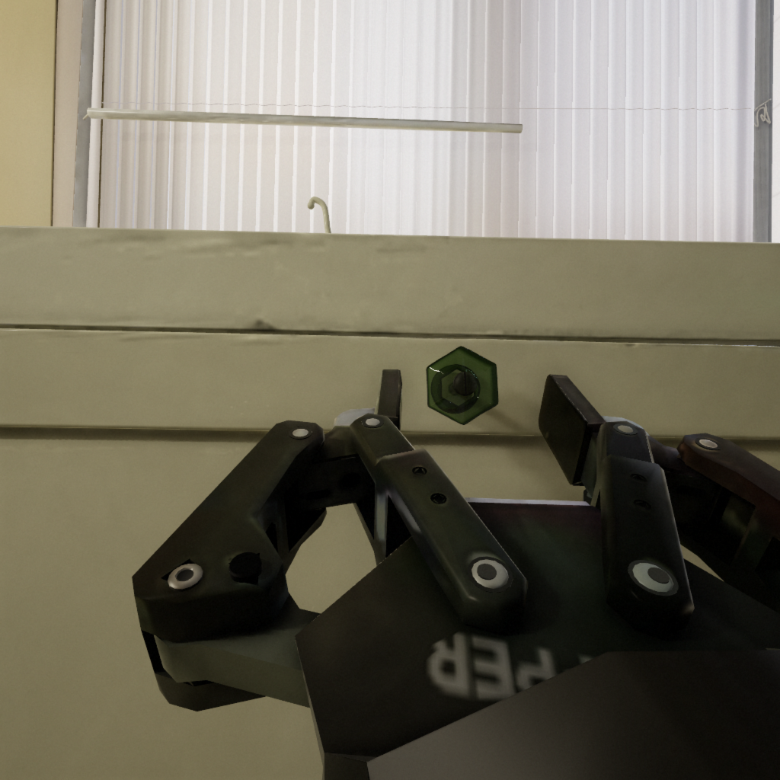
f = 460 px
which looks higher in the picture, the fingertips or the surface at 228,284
The surface at 228,284.
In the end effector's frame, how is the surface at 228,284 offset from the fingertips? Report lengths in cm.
10.4 centimetres to the left / 2.8 centimetres up / 5.3 centimetres forward.
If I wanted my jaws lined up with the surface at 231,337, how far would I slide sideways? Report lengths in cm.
10.0 centimetres to the left.
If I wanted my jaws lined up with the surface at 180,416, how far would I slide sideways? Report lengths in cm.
12.2 centimetres to the left.
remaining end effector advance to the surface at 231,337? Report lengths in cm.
3.6 centimetres.
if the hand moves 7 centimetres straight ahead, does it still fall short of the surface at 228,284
No.
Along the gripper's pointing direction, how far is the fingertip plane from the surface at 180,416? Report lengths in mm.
21 millimetres.
